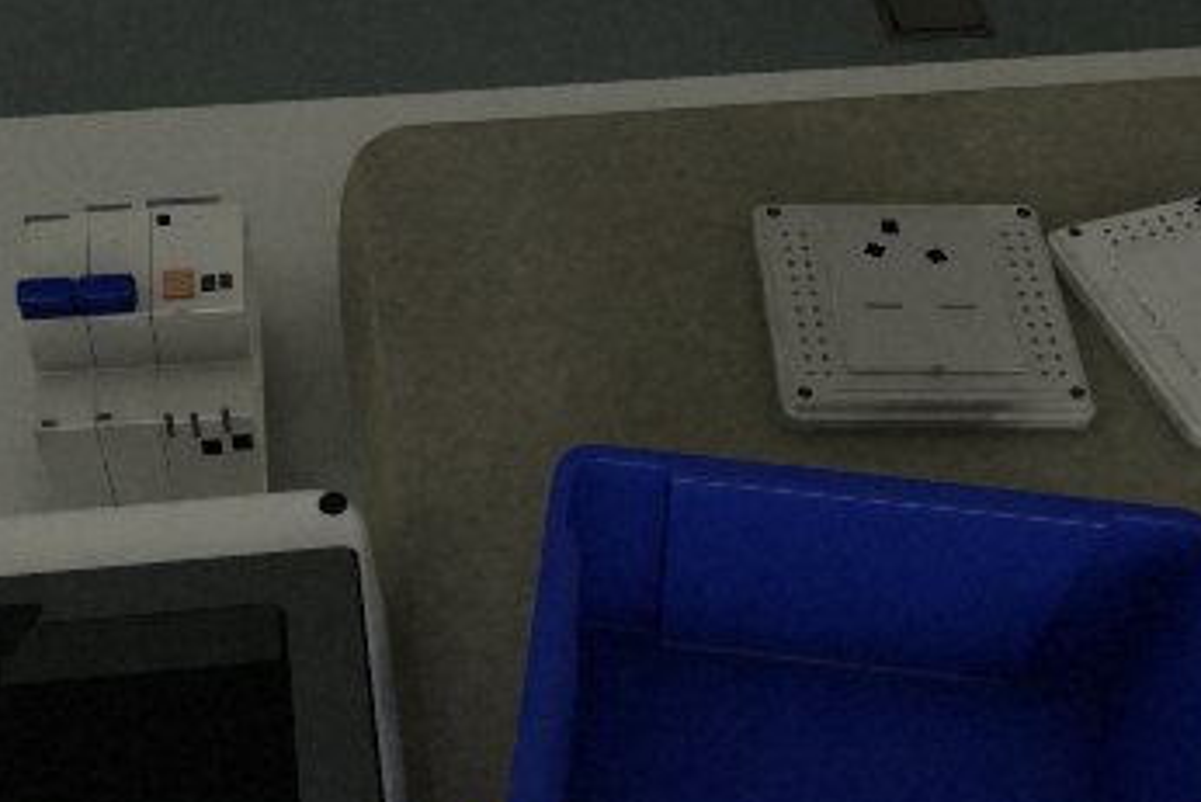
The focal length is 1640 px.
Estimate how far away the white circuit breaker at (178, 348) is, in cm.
47.4
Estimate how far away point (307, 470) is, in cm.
51.9
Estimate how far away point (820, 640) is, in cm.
39.2
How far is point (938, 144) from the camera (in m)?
0.519
